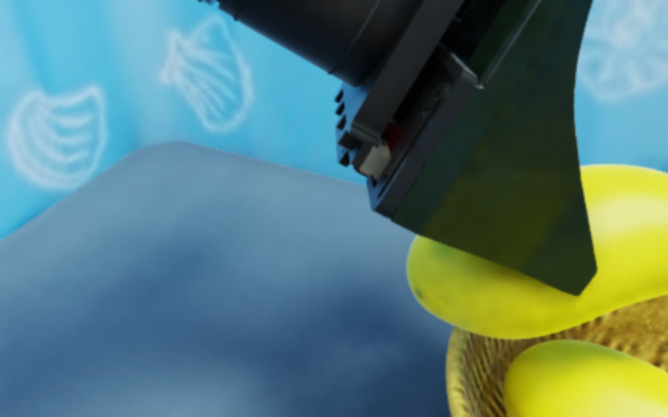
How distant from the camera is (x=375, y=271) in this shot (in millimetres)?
455

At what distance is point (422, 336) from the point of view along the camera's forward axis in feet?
1.323

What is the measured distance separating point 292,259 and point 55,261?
0.546 feet

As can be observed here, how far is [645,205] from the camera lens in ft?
0.834

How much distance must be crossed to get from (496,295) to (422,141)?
3.08 inches

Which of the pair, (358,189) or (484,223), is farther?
(358,189)

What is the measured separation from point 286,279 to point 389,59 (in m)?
0.261

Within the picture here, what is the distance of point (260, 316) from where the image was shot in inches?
16.87

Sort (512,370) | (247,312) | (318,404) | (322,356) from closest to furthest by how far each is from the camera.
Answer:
(512,370)
(318,404)
(322,356)
(247,312)

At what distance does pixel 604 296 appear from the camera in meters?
0.254

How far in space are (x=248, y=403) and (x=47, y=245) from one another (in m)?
0.223

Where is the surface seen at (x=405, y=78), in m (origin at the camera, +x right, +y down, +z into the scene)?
(0.022, -0.040, 0.218)

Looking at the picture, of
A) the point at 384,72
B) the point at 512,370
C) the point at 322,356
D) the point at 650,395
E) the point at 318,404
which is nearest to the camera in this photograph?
the point at 384,72

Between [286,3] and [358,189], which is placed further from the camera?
[358,189]

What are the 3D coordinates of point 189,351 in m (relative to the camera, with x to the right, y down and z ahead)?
(-0.083, 0.082, 0.408)

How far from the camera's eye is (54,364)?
0.408 metres

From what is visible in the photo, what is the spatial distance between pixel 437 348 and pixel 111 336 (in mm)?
192

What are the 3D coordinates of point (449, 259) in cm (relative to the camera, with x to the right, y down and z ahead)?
(4.3, 1.9, 26.5)

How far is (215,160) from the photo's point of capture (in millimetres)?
592

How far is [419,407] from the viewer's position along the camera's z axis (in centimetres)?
36.2

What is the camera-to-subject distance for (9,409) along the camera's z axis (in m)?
0.382

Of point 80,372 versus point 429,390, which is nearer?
point 429,390

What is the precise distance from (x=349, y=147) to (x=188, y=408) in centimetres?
20.8
